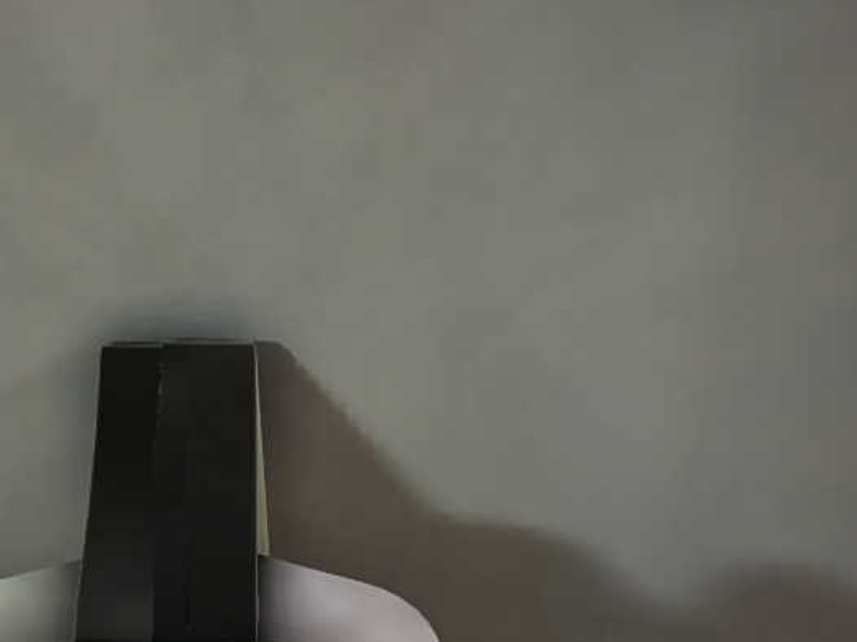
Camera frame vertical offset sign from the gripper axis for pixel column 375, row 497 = down
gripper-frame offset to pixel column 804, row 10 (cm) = 5 right / 3 up / 1 forward
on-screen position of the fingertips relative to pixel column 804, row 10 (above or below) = below
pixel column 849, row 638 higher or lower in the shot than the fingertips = lower
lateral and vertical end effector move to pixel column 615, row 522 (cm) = 4 right / 2 down
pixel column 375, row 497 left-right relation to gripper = right
